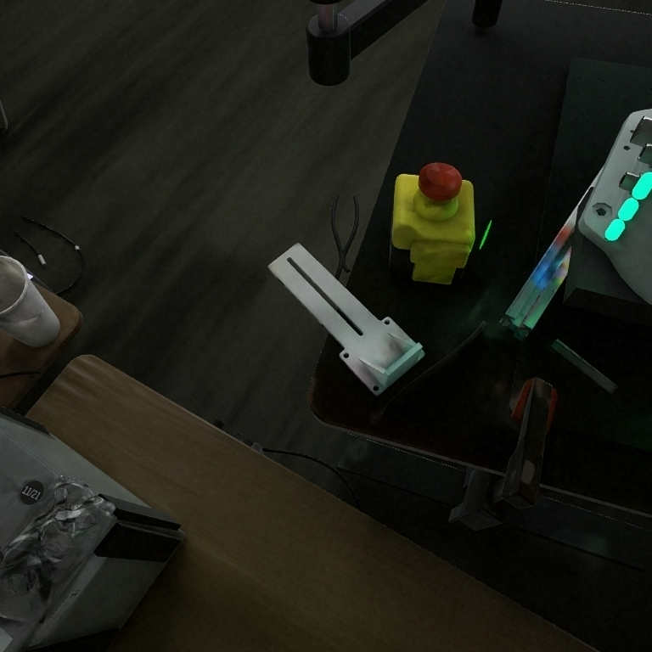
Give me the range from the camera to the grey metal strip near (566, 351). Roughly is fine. approximately 43 cm
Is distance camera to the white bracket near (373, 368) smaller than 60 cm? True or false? true
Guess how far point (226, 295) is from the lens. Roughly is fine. approximately 141 cm
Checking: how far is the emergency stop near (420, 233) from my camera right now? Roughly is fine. approximately 41 cm
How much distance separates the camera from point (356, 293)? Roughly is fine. approximately 47 cm
